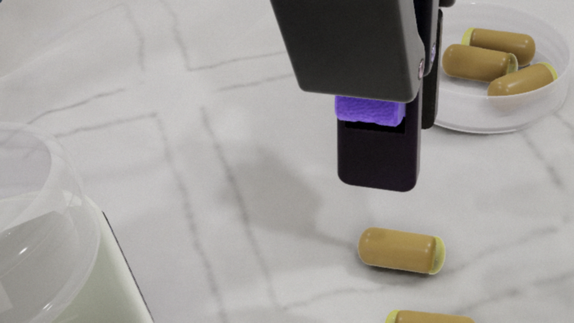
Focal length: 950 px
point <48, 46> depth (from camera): 0.496 m
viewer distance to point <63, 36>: 0.494 m
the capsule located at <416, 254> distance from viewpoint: 0.294 m
